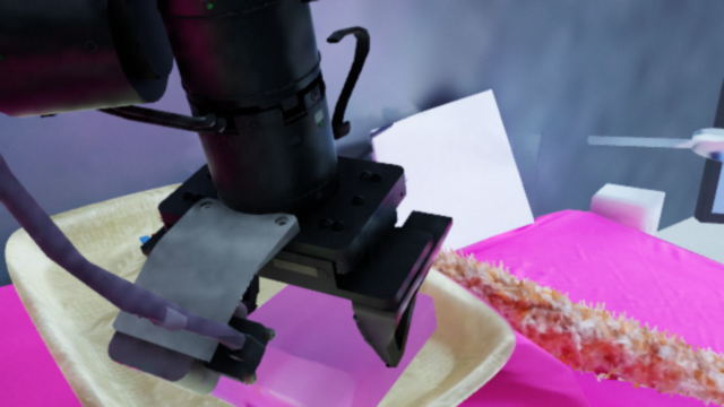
What distance is the spot at pixel column 220, row 404 from the camera at?
Answer: Somewhere near 348 mm.
Can you see whether the spot at pixel column 699, row 367 or the spot at pixel column 197, row 227 is farther from the camera?
Answer: The spot at pixel column 699, row 367 is the farther one.
How far is the spot at pixel column 217, row 42 to the spot at pixel column 266, row 308?
Answer: It's about 186 mm.
Could you figure out which of the spot at pixel column 217, row 42 and the spot at pixel column 266, row 308 is farther away?
Answer: The spot at pixel column 266, row 308 sits farther back.
depth of the spot at pixel column 388, row 330
Answer: I'd estimate 283 mm.
